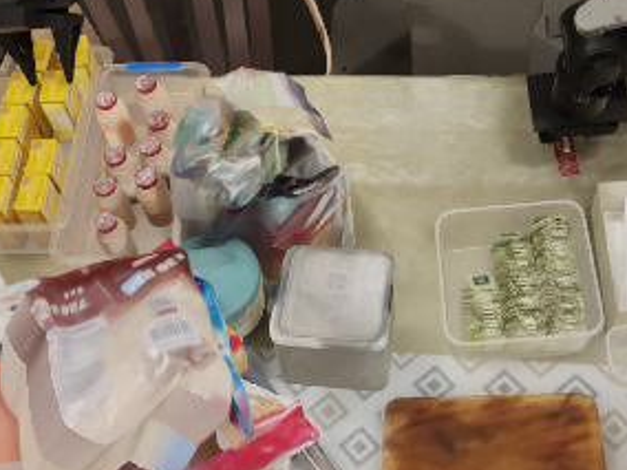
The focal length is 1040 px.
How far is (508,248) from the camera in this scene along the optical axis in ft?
3.643

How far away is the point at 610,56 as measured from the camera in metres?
0.978

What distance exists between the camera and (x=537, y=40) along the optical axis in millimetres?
1715

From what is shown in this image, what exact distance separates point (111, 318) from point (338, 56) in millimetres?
984

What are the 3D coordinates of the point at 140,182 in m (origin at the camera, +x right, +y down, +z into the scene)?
(-0.194, -0.059, 1.159)

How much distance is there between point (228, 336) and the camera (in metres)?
0.966

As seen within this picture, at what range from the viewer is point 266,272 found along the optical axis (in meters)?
1.162

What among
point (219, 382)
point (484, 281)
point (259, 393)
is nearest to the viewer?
point (219, 382)

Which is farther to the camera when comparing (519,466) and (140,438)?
(519,466)

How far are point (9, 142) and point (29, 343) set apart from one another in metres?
0.336

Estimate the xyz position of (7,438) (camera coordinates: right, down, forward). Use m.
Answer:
(-0.308, 0.205, 1.028)

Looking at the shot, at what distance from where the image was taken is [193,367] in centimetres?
87.3

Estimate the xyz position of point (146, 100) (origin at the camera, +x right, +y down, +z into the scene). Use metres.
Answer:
(-0.199, -0.160, 1.238)

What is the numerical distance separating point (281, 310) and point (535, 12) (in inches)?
24.08

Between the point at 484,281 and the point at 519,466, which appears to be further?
the point at 484,281

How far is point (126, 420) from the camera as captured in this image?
86.8cm

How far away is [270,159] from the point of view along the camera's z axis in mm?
1070

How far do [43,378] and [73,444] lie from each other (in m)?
0.079

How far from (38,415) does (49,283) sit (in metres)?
0.136

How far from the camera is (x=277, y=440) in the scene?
36.53 inches

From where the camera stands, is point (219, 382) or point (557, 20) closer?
point (219, 382)

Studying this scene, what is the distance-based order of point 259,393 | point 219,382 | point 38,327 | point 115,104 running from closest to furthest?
point 219,382 < point 38,327 < point 259,393 < point 115,104

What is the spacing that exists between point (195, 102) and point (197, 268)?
6.81 inches
